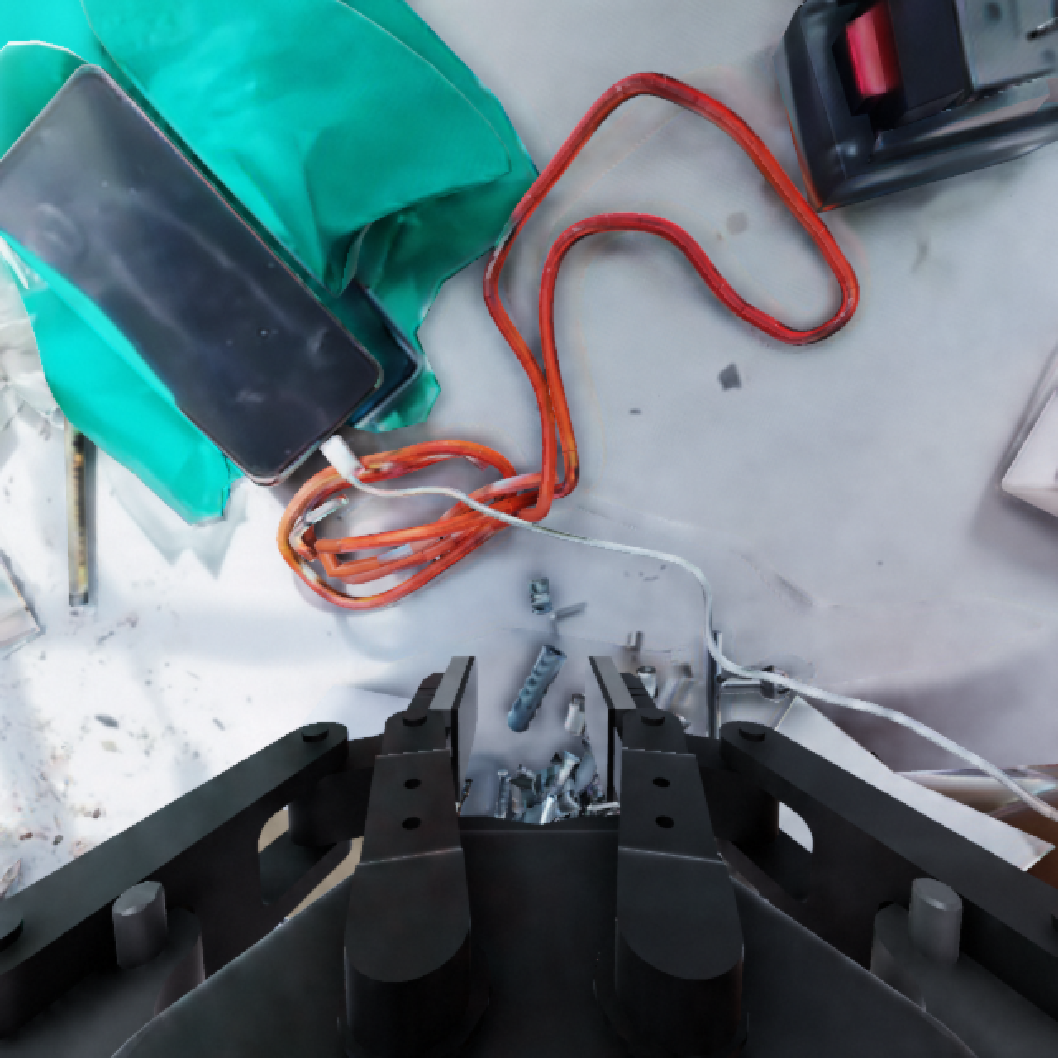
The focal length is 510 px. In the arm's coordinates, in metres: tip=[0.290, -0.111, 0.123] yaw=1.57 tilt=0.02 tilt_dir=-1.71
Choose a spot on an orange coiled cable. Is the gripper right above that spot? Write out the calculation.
Orange coiled cable: pixel (382, 467)
Going straight down, the gripper lands at: (532, 608)
Offset right in the image ≈ -0.066 m
Offset up in the image ≈ 0.066 m
Image right, in the arm's axes = (cos(yaw), sin(yaw)) = (cos(1.57), sin(1.57)) = (0.001, 1.000)
Image up, in the arm's axes = (-sin(yaw), cos(yaw)) = (-1.000, 0.001)
Move = offset right × image right + offset up × image up = -0.066 × (0.001, 1.000) + 0.066 × (-1.000, 0.001) = (-0.066, -0.066) m
Target = tip + move = (0.290, -0.111) + (-0.066, -0.066) = (0.224, -0.177) m
Length of the move = √((-0.066)² + (-0.066)²) = 0.093 m
Lined up (within 0.02 m)? 0.093 ≥ 0.02, so no
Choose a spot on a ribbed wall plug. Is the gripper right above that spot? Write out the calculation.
Ribbed wall plug: pixel (541, 685)
Going straight down, the gripper lands at: (532, 608)
Offset right in the image ≈ 0.004 m
Offset up in the image ≈ -0.033 m
Image right, in the arm's axes = (cos(yaw), sin(yaw)) = (cos(1.57), sin(1.57)) = (0.001, 1.000)
Image up, in the arm's axes = (-sin(yaw), cos(yaw)) = (-1.000, 0.001)
Move = offset right × image right + offset up × image up = 0.004 × (0.001, 1.000) + (-0.033) × (-1.000, 0.001) = (0.033, 0.004) m
Target = tip + move = (0.290, -0.111) + (0.033, 0.004) = (0.323, -0.107) m
Length of the move = √(0.033² + 0.004²) = 0.033 m
Lined up (within 0.02 m)? 0.033 ≥ 0.02, so no
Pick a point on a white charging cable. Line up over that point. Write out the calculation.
White charging cable: pixel (336, 453)
Going straight down, the gripper lands at: (532, 608)
Offset right in the image ≈ -0.084 m
Offset up in the image ≈ 0.071 m
Image right, in the arm's axes = (cos(yaw), sin(yaw)) = (cos(1.57), sin(1.57)) = (0.001, 1.000)
Image up, in the arm's axes = (-sin(yaw), cos(yaw)) = (-1.000, 0.001)
Move = offset right × image right + offset up × image up = -0.084 × (0.001, 1.000) + 0.071 × (-1.000, 0.001) = (-0.071, -0.084) m
Target = tip + move = (0.290, -0.111) + (-0.071, -0.084) = (0.219, -0.195) m
Length of the move = √((-0.071)² + (-0.084)²) = 0.110 m
Lined up to begin with (within 0.02 m)? 0.110 ≥ 0.02, so no
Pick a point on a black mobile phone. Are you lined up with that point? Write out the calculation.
Black mobile phone: pixel (271, 404)
Going straight down, the gripper lands at: (532, 608)
Offset right in the image ≈ -0.110 m
Offset up in the image ≈ 0.092 m
Image right, in the arm's axes = (cos(yaw), sin(yaw)) = (cos(1.57), sin(1.57)) = (0.001, 1.000)
Image up, in the arm's axes = (-sin(yaw), cos(yaw)) = (-1.000, 0.001)
Move = offset right × image right + offset up × image up = -0.110 × (0.001, 1.000) + 0.092 × (-1.000, 0.001) = (-0.092, -0.110) m
Target = tip + move = (0.290, -0.111) + (-0.092, -0.110) = (0.198, -0.221) m
Length of the move = √((-0.092)² + (-0.110)²) = 0.143 m
Lined up (within 0.02 m)? 0.143 ≥ 0.02, so no
